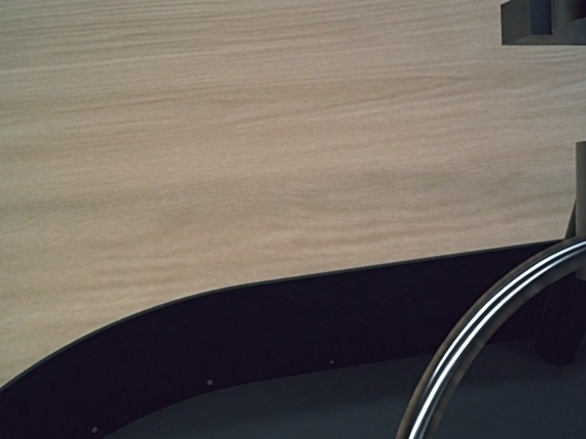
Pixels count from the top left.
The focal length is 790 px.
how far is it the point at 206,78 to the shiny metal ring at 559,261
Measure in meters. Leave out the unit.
0.231
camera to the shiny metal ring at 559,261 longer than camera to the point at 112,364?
no
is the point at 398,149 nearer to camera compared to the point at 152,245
no
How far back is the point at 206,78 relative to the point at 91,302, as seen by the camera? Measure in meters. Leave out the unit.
0.094
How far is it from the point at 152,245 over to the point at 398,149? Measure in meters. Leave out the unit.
0.092
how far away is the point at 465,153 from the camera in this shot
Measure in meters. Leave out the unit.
0.266
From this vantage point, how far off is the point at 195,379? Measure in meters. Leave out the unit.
0.182
